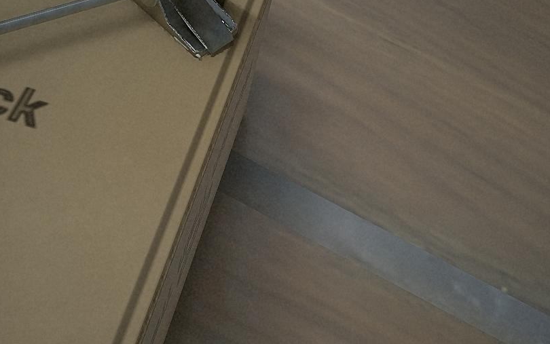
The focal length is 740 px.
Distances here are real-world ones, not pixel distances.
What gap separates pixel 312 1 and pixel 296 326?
0.15 meters

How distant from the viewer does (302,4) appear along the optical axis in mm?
312

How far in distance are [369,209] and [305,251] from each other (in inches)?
1.16

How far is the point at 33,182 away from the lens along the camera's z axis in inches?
6.35

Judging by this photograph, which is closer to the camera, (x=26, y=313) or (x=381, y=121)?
(x=26, y=313)

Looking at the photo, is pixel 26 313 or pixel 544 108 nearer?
pixel 26 313

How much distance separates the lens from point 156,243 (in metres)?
0.16

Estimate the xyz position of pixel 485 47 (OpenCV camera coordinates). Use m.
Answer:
(0.090, -0.053, 0.318)

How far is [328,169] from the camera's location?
264mm

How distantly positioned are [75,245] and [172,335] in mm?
73

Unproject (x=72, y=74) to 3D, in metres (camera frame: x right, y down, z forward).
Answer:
(-0.049, -0.024, 0.180)

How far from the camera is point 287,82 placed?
285 mm

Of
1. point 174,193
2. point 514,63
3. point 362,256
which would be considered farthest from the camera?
point 514,63

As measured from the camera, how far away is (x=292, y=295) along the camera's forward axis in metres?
0.23

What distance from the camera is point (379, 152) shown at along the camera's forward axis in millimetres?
274

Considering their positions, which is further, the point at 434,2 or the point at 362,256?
the point at 434,2

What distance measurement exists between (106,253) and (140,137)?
3.1 centimetres

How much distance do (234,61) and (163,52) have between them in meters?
0.02

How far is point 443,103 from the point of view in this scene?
294mm

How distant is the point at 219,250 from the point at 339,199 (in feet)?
0.16

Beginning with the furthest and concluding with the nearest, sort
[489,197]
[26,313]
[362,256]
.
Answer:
[489,197] > [362,256] > [26,313]

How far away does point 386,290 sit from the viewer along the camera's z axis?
24.1cm

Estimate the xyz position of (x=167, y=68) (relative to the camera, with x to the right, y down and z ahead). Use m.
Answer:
(-0.027, -0.026, 0.187)
